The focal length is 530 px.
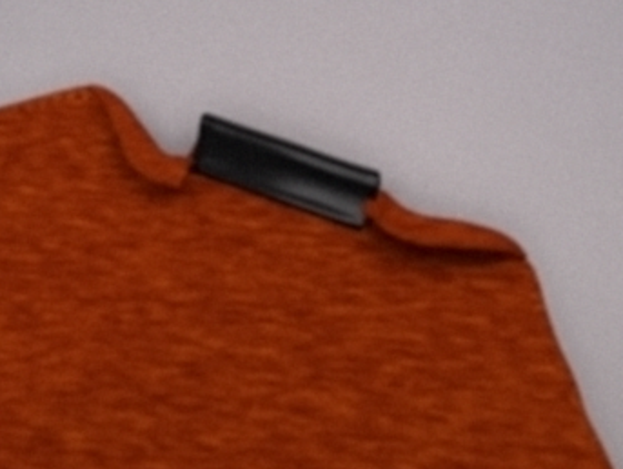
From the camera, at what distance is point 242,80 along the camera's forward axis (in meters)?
0.157

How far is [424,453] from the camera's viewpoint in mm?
121

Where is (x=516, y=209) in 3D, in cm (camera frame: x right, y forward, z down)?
(5.2, 15.4, -0.6)

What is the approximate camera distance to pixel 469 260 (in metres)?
0.142

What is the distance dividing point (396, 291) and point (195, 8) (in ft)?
0.345

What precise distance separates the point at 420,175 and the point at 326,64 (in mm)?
43

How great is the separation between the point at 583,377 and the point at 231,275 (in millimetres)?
87

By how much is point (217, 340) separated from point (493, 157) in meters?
0.091

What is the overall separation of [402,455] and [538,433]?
1.23 inches

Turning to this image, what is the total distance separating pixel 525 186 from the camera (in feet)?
0.517

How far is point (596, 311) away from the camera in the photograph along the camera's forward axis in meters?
0.146

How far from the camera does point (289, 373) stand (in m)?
0.123

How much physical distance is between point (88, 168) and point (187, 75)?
0.137 ft

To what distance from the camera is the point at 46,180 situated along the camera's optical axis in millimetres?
132

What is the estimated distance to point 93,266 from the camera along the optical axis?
0.409 ft

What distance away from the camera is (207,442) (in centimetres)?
11.3

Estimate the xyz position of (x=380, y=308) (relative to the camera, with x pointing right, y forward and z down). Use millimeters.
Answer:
(15, 133, 18)

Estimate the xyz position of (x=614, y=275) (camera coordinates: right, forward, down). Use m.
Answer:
(0.074, 0.151, 0.011)
